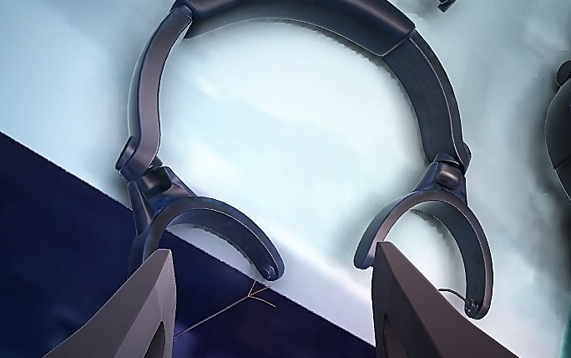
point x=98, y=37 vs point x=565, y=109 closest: point x=98, y=37
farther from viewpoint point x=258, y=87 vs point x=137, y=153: point x=258, y=87
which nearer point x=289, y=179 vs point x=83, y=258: point x=289, y=179
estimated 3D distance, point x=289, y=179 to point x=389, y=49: 85mm
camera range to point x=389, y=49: 315mm
